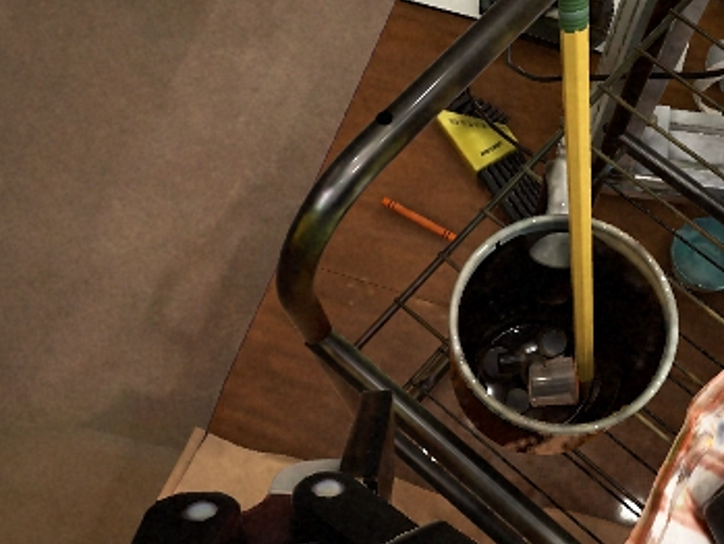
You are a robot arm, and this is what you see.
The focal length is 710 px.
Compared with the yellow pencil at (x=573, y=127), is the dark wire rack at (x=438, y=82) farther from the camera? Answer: Yes
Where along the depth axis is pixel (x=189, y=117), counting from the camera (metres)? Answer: 1.684 m
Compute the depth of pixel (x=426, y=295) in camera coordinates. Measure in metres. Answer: 0.653 m
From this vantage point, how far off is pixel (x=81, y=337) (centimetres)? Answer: 151.5 cm
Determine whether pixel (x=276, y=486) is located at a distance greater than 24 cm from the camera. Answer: No
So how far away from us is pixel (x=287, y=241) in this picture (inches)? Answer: 9.9 in
